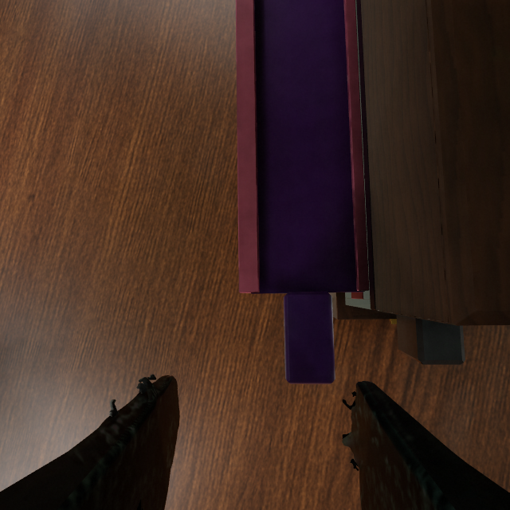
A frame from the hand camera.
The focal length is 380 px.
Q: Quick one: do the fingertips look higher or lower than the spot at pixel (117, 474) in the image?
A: The fingertips are higher in the image.
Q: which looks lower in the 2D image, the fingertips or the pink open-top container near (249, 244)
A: The fingertips are lower in the 2D image.
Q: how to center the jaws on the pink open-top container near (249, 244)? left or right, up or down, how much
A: You point straight at the pink open-top container near (249, 244) after moving 0.6 cm to the left and 2.7 cm up.
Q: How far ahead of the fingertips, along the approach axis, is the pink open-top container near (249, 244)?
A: Along where the gripper points, the separation between its tips and the pink open-top container near (249, 244) is 3.4 cm.
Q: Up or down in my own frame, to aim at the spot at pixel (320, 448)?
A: For pointing at the spot at pixel (320, 448), the required shift in the wrist image is down.
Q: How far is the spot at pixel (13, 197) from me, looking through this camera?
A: From the lens, the spot at pixel (13, 197) is about 24.6 cm away.
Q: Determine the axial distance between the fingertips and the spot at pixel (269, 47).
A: In the gripper's forward direction, the gap from the tips to the spot at pixel (269, 47) measures 6.8 cm.
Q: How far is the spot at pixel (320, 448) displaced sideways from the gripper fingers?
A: Compared with the fingertips, the spot at pixel (320, 448) sits off to the side by 3.0 cm to the right.
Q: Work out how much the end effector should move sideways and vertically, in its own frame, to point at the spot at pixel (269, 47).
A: Aligning the claw with the spot at pixel (269, 47) in the gripper's own frame takes 0.1 cm to the left and 8.2 cm up.
